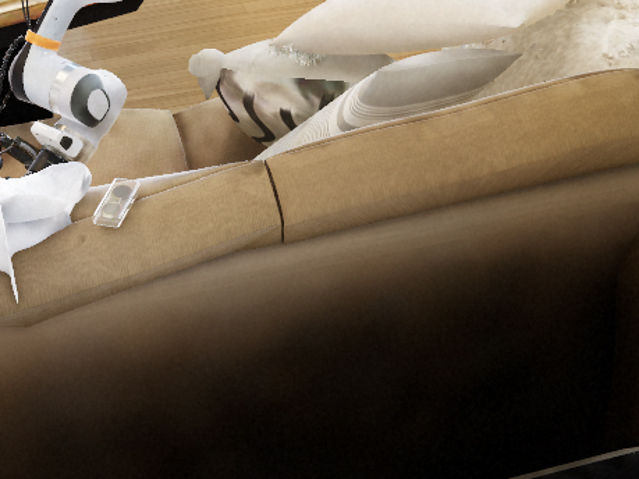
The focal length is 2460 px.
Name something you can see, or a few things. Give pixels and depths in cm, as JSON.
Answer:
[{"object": "couch", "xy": [487, 144], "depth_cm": 402.3}]

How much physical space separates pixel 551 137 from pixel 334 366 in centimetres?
53.5

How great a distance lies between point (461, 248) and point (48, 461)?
773mm

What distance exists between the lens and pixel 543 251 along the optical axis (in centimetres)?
414.1

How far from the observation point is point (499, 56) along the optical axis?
4.193 m

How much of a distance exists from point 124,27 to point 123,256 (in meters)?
2.173

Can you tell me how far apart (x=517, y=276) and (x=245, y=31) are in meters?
1.944

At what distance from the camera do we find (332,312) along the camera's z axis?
13.385 ft

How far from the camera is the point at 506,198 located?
160.57 inches

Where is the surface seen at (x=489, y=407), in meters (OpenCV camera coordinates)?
(0.298, 0.294, 4.312)

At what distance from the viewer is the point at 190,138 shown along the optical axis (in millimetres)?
4780

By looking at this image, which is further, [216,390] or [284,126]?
[284,126]

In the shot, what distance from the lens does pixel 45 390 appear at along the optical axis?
3.993 m

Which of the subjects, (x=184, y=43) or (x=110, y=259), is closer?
(x=110, y=259)

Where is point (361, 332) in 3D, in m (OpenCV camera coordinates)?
(0.070, 0.155, 4.124)

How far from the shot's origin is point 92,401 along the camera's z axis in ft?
13.243

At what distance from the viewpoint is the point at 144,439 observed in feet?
13.506

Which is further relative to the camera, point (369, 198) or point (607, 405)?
point (607, 405)
